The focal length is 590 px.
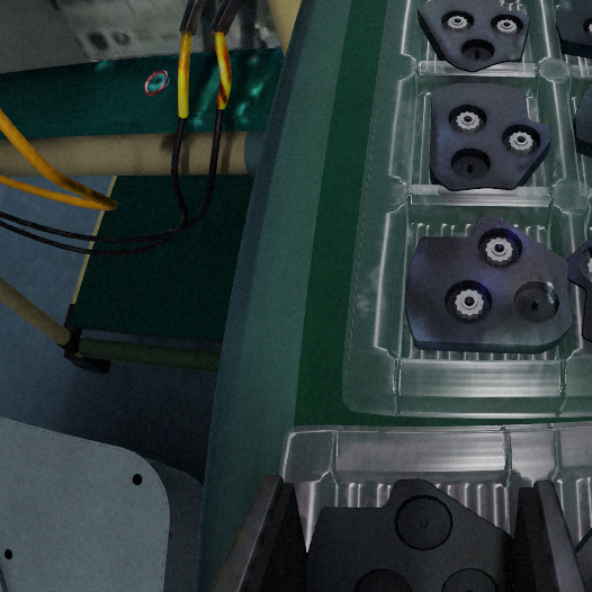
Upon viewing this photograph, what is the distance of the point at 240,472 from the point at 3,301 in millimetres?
730

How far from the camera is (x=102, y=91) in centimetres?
41.6

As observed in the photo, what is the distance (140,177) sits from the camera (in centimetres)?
101.2

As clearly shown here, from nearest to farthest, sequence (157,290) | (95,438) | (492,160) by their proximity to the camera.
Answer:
1. (492,160)
2. (157,290)
3. (95,438)

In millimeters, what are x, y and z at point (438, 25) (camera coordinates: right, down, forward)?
(53, -106, 209)

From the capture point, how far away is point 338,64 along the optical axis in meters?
0.22

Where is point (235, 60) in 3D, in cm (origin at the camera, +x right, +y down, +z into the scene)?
(-4.8, -16.5, 39.9)

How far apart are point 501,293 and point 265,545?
3.76 inches

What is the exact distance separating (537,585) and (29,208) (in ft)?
4.55

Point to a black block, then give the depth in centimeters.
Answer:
[441,565], 12.2 centimeters

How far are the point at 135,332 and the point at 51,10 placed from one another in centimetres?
57.3

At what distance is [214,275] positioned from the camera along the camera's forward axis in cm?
89.4

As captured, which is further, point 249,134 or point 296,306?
point 249,134

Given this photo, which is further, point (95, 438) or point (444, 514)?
point (95, 438)

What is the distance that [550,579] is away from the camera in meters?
0.09

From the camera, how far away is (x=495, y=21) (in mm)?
208

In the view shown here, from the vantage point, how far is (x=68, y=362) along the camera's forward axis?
3.577 ft

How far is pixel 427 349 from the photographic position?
16.3cm
